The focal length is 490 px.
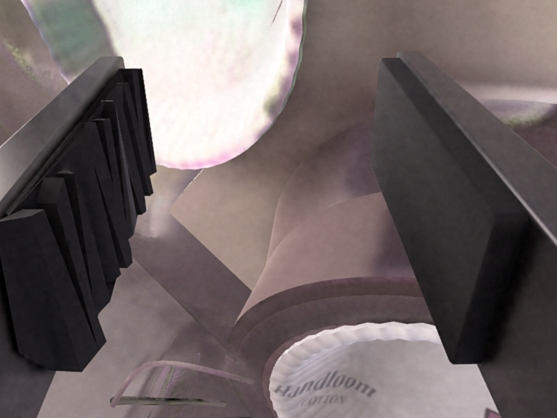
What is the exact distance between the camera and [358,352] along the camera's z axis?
223 mm

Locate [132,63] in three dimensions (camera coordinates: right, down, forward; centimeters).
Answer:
(-7.5, -7.5, 25.5)

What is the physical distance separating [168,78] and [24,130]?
20.1 centimetres

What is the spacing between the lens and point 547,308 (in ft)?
0.128

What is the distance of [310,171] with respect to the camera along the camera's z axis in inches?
8.94

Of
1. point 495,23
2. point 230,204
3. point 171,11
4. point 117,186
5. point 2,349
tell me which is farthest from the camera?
point 230,204

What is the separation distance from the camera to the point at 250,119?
0.191 metres

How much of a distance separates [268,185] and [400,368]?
0.112m

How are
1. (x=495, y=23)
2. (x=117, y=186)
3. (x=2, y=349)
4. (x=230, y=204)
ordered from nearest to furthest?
(x=2, y=349) → (x=117, y=186) → (x=495, y=23) → (x=230, y=204)

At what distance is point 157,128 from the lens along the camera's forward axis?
240mm

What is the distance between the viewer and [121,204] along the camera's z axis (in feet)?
0.223

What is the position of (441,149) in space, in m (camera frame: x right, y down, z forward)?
(0.018, -0.006, 0.054)

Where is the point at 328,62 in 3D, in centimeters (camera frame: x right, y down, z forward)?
(2.0, -5.9, 20.0)

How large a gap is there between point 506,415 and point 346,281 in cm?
10.7

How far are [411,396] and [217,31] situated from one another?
190mm

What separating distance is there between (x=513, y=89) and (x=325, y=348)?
116mm

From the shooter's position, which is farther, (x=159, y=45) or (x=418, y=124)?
(x=159, y=45)

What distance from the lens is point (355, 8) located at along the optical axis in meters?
0.181

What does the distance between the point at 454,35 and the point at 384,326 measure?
0.104 metres

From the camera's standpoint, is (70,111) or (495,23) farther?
(495,23)

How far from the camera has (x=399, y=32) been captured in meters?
0.181

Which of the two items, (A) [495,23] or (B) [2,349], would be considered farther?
(A) [495,23]

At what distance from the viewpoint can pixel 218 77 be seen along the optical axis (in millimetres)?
227
